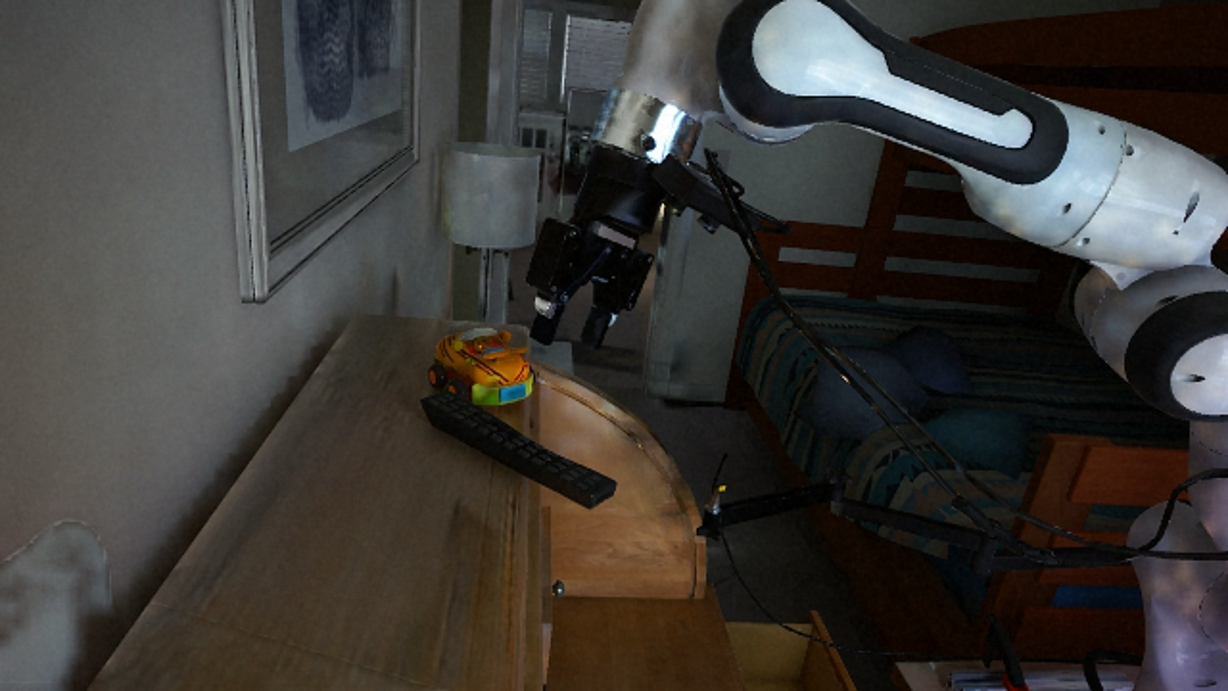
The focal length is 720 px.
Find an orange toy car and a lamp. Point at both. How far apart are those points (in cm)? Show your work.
Orange toy car: at (484, 365), depth ~ 74.9 cm
Lamp: at (490, 212), depth ~ 180.8 cm
Offset in the image plane ~ 39.6 cm
Depth offset = 180.8 - 74.9 = 105.9 cm
Distance = sqrt(offset in the image plane**2 + depth offset**2) = sqrt(39.6**2 + 105.9**2) = 113.1 cm
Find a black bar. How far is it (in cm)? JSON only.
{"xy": [513, 450], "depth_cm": 65.1}
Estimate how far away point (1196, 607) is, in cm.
71.5
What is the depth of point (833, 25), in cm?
48.5
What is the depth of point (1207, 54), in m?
1.733
